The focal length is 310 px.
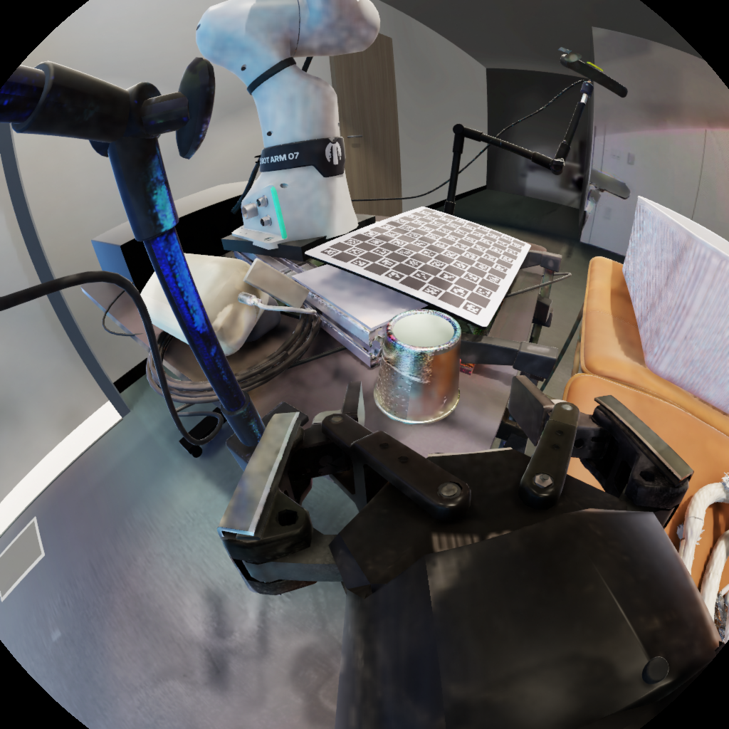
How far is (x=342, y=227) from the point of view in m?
0.412

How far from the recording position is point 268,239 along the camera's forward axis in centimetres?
41.4

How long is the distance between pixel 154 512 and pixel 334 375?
3.562ft

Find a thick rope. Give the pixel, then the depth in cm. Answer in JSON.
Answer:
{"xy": [692, 505], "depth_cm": 13.4}

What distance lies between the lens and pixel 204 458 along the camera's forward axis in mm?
1074

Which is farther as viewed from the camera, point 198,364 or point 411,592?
point 198,364

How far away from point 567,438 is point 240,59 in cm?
47.9

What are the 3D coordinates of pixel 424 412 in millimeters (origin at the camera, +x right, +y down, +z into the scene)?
(46, 36, 234)

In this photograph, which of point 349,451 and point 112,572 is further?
point 112,572

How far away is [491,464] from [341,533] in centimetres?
5.1

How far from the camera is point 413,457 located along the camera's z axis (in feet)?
0.281

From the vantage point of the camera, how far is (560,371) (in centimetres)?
128.8

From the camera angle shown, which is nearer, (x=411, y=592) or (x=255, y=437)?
(x=411, y=592)

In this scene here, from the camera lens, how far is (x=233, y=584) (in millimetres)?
713

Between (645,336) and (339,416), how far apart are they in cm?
39.1

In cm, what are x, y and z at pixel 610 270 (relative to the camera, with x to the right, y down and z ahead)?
(49.6, -18.9, 47.9)

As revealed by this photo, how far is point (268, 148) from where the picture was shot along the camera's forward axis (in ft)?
1.101

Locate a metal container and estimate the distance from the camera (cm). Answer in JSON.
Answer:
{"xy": [413, 384], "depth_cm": 22.1}

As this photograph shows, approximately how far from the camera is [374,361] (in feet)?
0.945
